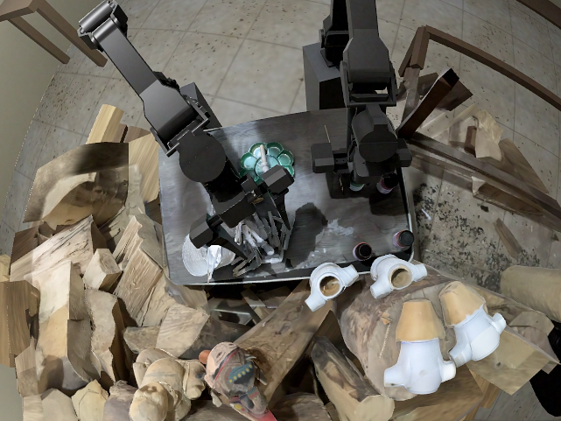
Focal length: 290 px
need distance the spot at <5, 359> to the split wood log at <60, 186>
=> distance from the spot at <5, 359> to the split wood log at <60, 186> is roughly 0.907 m
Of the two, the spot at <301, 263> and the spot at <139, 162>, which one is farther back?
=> Of the two, the spot at <301, 263> and the spot at <139, 162>, the farther is the spot at <139, 162>.
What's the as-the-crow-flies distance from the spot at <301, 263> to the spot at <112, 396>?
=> The real-world distance between the spot at <301, 263> and the spot at <112, 396> is approximately 0.488 m.
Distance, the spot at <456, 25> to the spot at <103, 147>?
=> The estimated distance from the spot at <103, 147> to the spot at <456, 25> is 2.083 m.
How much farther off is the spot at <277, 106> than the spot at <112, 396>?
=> Compared with the spot at <112, 396>, the spot at <277, 106> is farther from the lens by 1.020 m.
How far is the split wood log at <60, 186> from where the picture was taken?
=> The split wood log at <60, 186> lies at roughly 0.647 m from the camera.
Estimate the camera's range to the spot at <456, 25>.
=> The image puts the spot at <456, 25> at a depth of 1.404 m.
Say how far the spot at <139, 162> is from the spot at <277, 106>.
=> The real-world distance between the spot at <139, 162> and the spot at <277, 106> is approximately 0.774 m.
